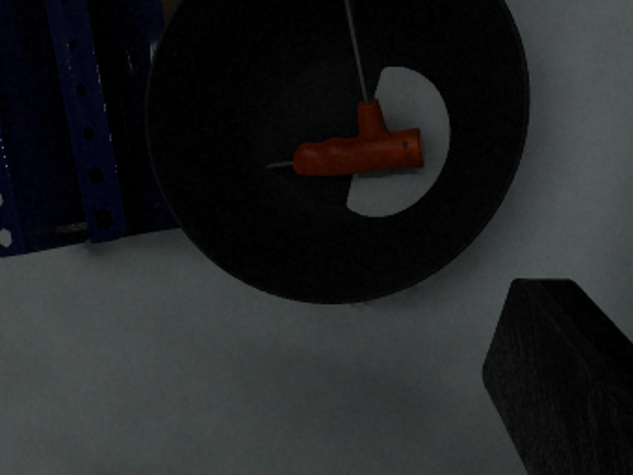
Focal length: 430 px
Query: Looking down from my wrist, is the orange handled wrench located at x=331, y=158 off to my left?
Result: no
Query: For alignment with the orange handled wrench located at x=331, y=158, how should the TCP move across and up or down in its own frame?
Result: right: 1.4in, down: 1.7in
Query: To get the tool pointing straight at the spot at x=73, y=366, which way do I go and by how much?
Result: left: 6.1in, down: 8.8in
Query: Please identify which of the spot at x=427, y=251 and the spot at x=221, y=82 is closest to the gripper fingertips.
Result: the spot at x=427, y=251
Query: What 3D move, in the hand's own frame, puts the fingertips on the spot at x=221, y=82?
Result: left: 1.0in, down: 0.4in, forward: 7.6in
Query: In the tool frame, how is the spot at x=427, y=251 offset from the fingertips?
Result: right: 3.1in, down: 2.7in, forward: 4.3in
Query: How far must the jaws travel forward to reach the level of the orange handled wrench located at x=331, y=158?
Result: 6.3in
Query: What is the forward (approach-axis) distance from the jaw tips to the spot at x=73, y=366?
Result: 6.8in
